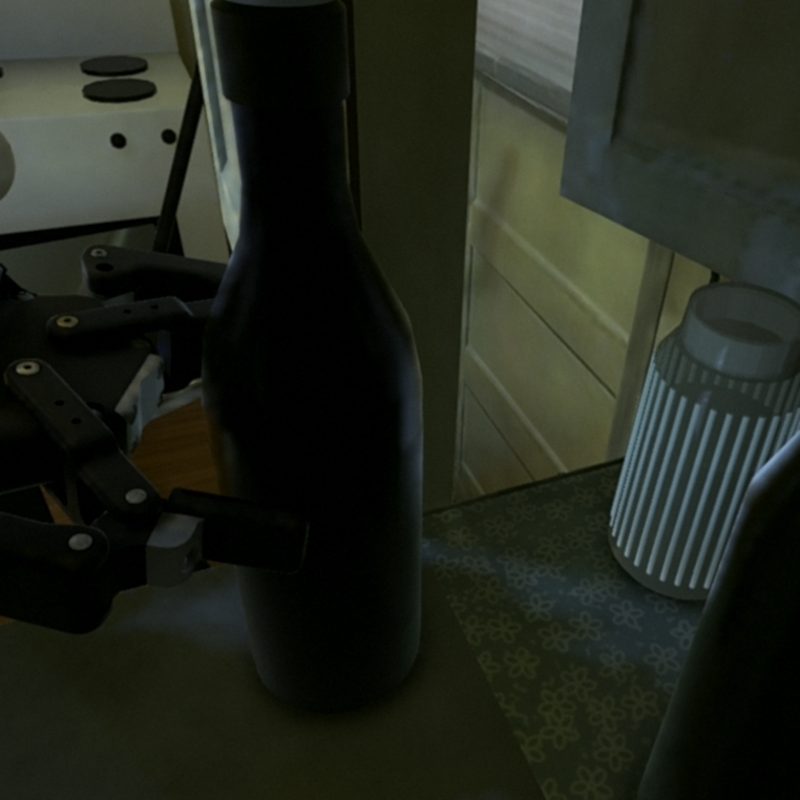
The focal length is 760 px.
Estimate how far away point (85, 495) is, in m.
0.212
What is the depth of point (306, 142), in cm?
18.0
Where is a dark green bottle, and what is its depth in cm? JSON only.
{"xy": [346, 639], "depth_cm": 26.3}
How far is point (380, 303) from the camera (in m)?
0.211
